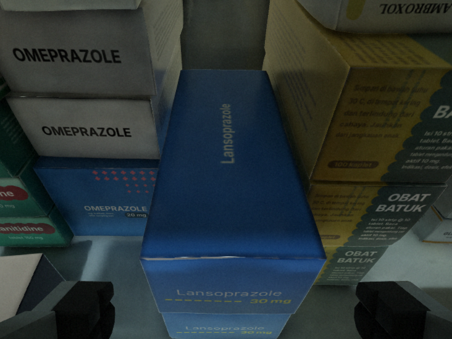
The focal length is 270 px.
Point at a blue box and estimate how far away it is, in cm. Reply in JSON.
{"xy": [210, 198], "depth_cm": 13.2}
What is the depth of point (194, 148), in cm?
15.9
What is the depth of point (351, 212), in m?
0.155
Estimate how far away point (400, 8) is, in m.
0.118
